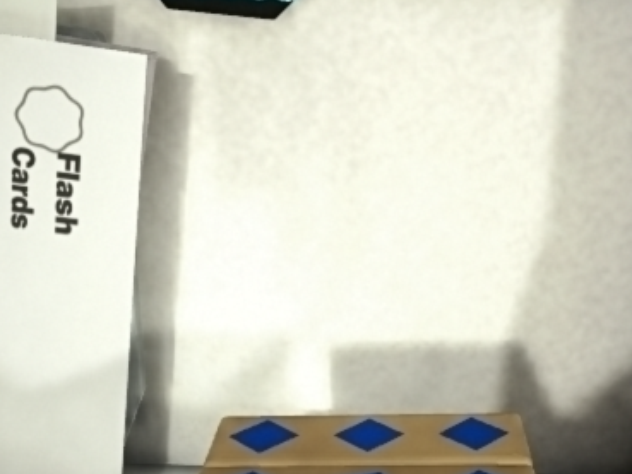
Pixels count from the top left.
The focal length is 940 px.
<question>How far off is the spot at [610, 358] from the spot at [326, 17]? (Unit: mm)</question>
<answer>Somewhere around 127 millimetres.</answer>
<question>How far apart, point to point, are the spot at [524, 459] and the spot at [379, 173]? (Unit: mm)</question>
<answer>It's about 123 millimetres.</answer>
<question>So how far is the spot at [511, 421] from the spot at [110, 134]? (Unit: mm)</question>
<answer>About 120 millimetres.</answer>
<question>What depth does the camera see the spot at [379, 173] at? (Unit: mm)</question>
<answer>That's 263 millimetres.</answer>
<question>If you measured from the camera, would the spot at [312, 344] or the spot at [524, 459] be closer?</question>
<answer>The spot at [524, 459], by the look of it.</answer>
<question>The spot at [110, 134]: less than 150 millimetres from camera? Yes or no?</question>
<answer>No.</answer>
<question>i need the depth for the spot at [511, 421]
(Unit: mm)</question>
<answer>Around 166 millimetres.</answer>
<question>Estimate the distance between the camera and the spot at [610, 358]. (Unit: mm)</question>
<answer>It's about 272 millimetres away.</answer>
